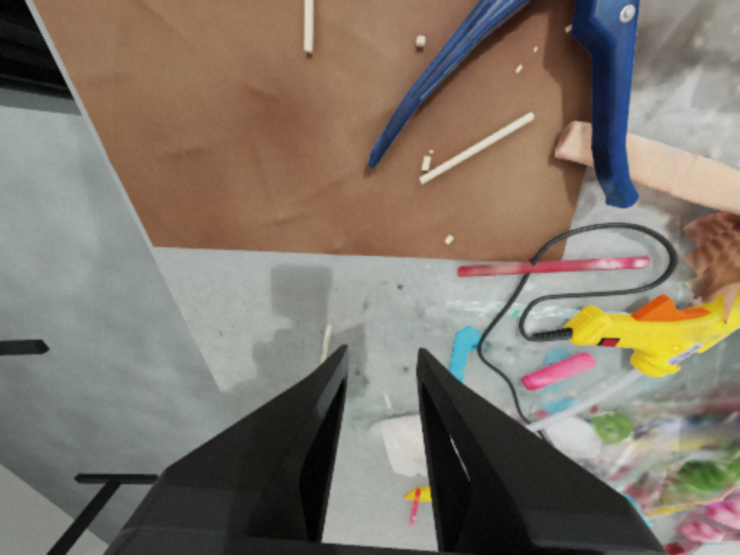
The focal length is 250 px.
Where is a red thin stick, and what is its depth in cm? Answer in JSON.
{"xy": [633, 263], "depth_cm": 18.5}
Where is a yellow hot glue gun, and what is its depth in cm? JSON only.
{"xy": [674, 331], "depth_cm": 19.4}
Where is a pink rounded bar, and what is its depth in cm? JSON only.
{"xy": [542, 377], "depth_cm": 23.5}
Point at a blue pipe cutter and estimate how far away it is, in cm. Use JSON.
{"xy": [609, 74], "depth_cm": 12.5}
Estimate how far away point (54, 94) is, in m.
0.292
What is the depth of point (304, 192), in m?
0.178
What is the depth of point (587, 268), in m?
0.189
